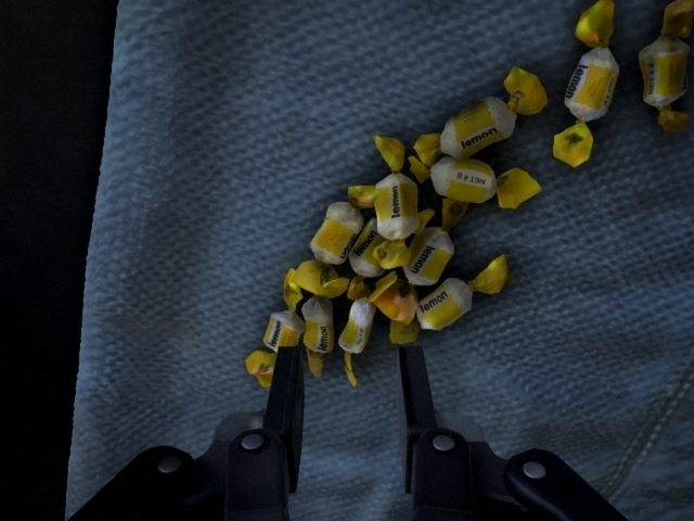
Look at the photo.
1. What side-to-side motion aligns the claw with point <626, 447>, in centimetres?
13.9 cm to the right
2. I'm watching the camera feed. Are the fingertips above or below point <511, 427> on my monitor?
Above
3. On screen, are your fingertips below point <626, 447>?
No
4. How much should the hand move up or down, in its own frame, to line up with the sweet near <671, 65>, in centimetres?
7.7 cm up
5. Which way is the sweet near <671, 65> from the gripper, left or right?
Right
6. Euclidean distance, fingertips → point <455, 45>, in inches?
~4.9 in
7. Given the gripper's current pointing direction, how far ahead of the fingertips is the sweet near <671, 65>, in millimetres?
~71 mm
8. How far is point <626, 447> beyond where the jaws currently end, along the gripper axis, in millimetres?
~86 mm
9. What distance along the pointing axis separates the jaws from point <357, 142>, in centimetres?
~8.7 cm
